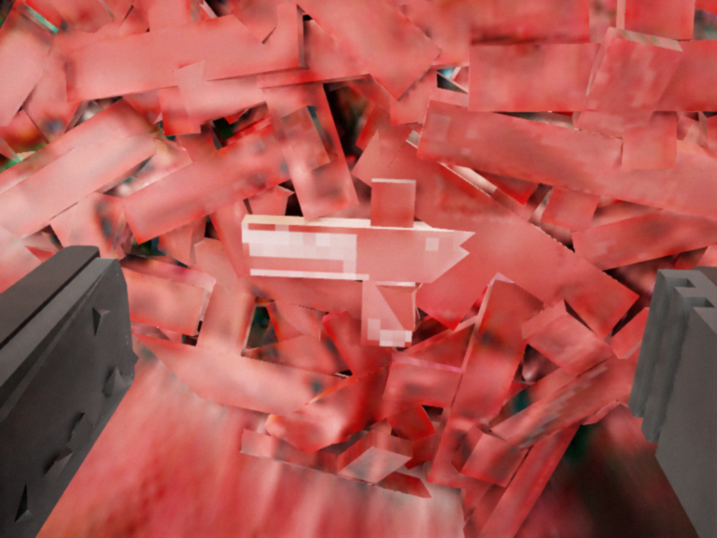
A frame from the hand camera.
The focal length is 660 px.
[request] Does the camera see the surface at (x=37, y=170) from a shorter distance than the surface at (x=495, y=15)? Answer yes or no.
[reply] No
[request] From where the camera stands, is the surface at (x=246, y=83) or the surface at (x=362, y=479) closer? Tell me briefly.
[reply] The surface at (x=246, y=83) is the nearer one.
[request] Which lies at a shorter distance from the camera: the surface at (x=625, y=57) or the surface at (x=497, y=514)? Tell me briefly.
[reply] the surface at (x=625, y=57)
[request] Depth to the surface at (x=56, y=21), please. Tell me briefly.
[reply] Looks like 10.0 centimetres.
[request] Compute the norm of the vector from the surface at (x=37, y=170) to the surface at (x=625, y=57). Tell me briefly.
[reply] roughly 9.2 centimetres
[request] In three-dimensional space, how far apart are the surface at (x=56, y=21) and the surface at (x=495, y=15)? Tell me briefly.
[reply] My estimate is 6.6 centimetres.
